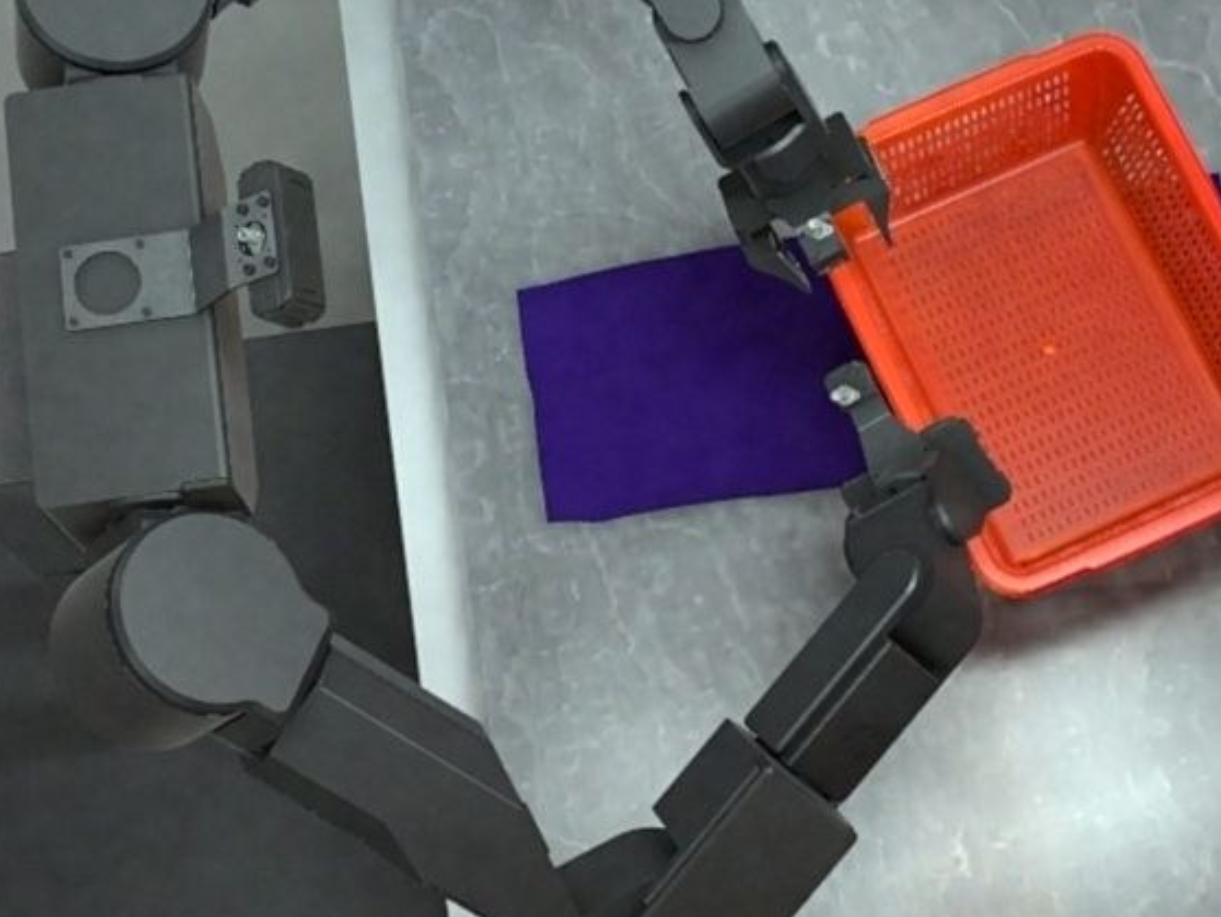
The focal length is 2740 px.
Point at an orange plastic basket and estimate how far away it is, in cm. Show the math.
Location: (985, 303)
Opposite edges: (950, 85), (1177, 537)
Span in pixels = √((1177 - 950)² + (537 - 85)²) = 506 px
Real span ≈ 36.5 cm
Depth = focal length × real span / span in pixels = 2740 × 36.5 / 506 = 197.6 cm
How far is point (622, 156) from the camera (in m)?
2.158
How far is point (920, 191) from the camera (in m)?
2.046
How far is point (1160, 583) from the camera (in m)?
2.065
